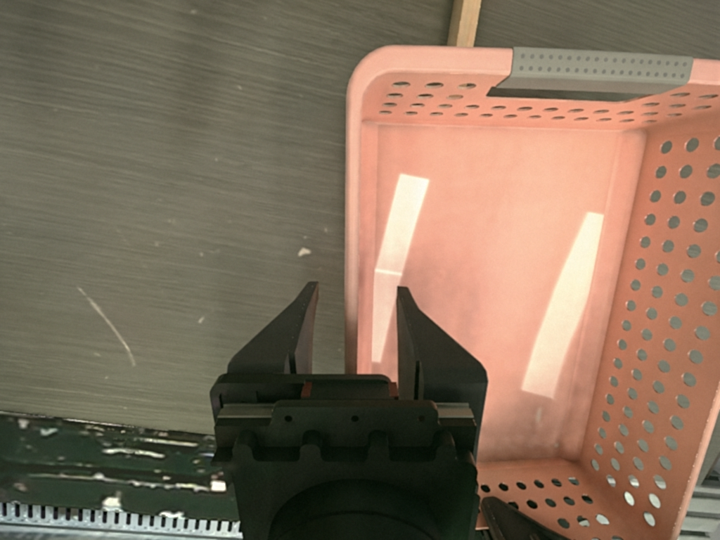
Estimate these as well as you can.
Question: Looking at this photo, would you say the spot at pixel (338, 112) is nearer to the camera than the spot at pixel (403, 162)?
Answer: no

Question: Find the difference in distance from the camera, the spot at pixel (188, 152) versus the spot at pixel (675, 278). Reply in plain English.
Answer: 5.3 centimetres, approximately.

Question: depth of the spot at pixel (35, 441) relative to the empty pink basket seen at (501, 268), how much more
Reply in plain English.
Answer: My estimate is 6.4 centimetres.

